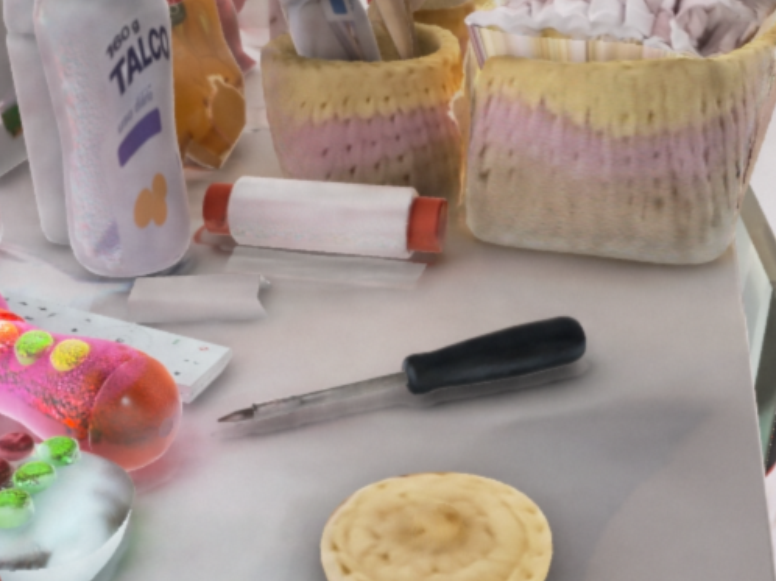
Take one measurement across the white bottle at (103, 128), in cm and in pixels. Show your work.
Physical size ≈ 5.7 cm
Edges: (59, 133), (174, 121)
Size in pixels = √((174 - 59)² + (133 - 121)²) = 116 px
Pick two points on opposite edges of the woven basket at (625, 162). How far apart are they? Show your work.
Physical size ≈ 15.9 cm
Edges: (470, 103), (772, 114)
Size in pixels = √((772 - 470)² + (114 - 103)²) = 302 px
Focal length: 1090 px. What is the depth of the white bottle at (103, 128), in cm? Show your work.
Depth = focal length · physical size / size in pixels = 1090 · 5.7 / 116 = 53.6 cm
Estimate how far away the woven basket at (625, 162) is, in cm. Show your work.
Depth = focal length · physical size / size in pixels = 1090 · 15.9 / 302 = 57.4 cm
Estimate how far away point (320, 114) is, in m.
0.596
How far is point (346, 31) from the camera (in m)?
0.579
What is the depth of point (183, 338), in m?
0.488
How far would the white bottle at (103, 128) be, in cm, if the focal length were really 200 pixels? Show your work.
Depth = focal length · physical size / size in pixels = 200 · 5.7 / 116 = 9.8 cm
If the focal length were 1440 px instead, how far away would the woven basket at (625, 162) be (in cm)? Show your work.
Depth = focal length · physical size / size in pixels = 1440 · 15.9 / 302 = 75.8 cm
